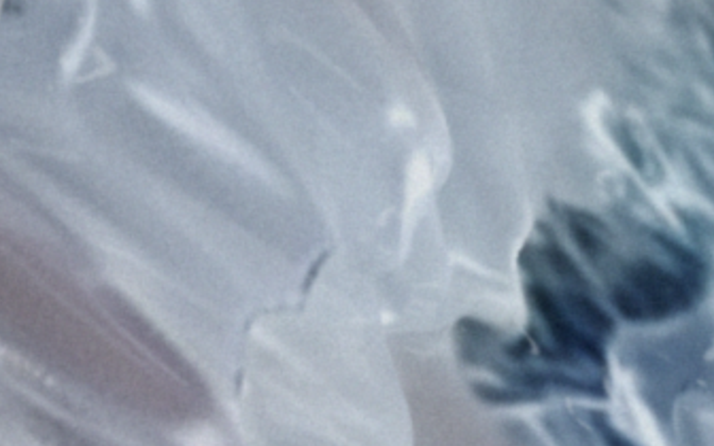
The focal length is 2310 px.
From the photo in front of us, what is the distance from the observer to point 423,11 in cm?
65.4

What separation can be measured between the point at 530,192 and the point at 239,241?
0.089 m

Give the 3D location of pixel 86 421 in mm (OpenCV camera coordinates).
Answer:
(-73, 54, 625)

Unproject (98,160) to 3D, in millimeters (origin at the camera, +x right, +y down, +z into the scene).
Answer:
(-70, -17, 630)

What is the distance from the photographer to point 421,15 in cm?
65.4

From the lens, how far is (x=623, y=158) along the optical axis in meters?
0.664

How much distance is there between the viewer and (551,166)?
0.662 m

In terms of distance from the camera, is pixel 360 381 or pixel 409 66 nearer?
pixel 360 381

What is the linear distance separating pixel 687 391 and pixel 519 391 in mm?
49

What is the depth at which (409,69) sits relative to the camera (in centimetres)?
63.2

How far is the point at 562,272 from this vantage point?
65.8cm

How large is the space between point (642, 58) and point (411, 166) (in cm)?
8.8

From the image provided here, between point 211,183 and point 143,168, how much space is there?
0.020m

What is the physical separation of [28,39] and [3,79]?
0.046 feet

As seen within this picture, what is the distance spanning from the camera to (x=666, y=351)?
2.145 ft

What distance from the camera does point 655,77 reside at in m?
0.666

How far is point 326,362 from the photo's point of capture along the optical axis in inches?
23.58

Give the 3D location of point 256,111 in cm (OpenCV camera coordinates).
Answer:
(-2.7, -3.0, 62.4)

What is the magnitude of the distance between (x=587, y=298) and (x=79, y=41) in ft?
0.524
